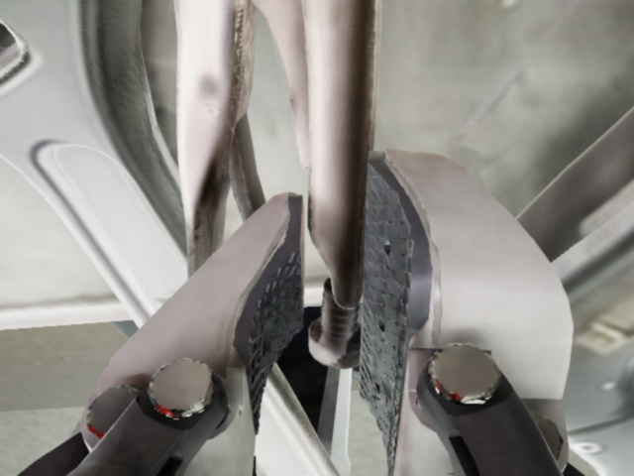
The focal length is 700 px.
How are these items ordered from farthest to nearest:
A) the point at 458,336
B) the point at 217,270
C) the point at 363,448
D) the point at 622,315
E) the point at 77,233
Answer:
the point at 363,448 > the point at 77,233 > the point at 622,315 > the point at 217,270 > the point at 458,336

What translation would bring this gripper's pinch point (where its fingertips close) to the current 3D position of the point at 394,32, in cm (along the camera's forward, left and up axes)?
(1.9, -1.3, 3.8)

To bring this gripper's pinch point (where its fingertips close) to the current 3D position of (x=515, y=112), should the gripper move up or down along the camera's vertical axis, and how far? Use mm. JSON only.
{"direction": "up", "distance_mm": 23}

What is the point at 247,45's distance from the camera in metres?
0.11

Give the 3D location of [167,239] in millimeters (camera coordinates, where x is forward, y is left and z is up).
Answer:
(187, 40, 0)

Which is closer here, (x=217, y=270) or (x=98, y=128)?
(x=217, y=270)

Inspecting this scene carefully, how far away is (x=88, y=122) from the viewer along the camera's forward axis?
6.00 inches

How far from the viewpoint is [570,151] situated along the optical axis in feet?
0.55

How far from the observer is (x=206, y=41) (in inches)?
4.28

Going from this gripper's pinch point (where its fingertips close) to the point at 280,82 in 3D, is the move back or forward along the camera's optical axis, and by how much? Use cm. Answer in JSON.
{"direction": "forward", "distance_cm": 3.1}

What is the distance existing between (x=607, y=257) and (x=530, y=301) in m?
0.04

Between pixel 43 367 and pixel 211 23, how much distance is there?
1.91 metres

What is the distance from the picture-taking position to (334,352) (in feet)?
0.46

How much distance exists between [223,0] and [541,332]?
0.07 m

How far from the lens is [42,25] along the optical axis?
0.13m

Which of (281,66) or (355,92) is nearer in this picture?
(355,92)

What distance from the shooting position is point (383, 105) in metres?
0.16

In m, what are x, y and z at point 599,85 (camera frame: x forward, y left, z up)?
(0.155, -0.062, 0.033)

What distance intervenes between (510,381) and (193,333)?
43mm

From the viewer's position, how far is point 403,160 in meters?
0.10

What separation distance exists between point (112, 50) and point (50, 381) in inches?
75.71

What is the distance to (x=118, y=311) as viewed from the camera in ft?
0.78

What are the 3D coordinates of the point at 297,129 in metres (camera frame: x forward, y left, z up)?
(0.119, 0.003, 0.018)

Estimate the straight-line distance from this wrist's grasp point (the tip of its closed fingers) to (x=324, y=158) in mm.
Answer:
17

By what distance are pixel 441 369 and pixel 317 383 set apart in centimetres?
75.6

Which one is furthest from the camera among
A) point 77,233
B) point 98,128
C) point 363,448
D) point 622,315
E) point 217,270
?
point 363,448

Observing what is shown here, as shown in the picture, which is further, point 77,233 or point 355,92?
point 77,233
